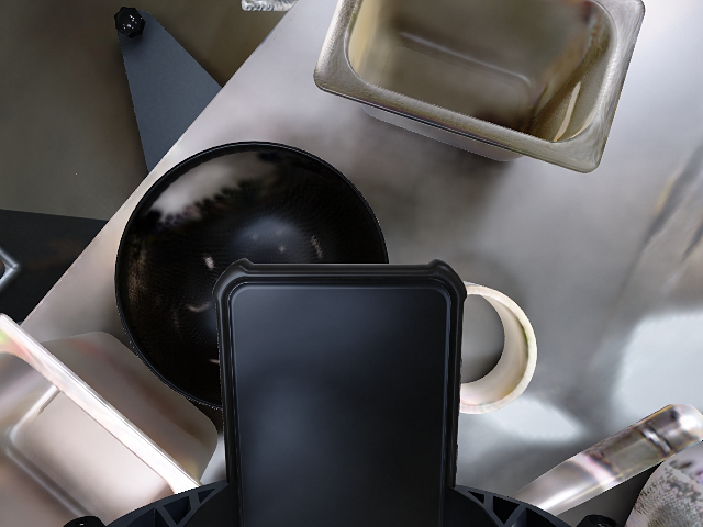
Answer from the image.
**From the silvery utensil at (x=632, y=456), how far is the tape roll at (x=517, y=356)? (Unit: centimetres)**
9.2 centimetres.

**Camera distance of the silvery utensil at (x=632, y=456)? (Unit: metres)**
0.298 metres.

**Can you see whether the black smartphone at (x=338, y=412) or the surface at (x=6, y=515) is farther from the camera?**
The surface at (x=6, y=515).

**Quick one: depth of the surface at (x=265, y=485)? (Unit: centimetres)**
16.0 centimetres.

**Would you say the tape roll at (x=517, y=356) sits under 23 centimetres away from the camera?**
No.

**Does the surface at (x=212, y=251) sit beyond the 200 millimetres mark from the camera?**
Yes.

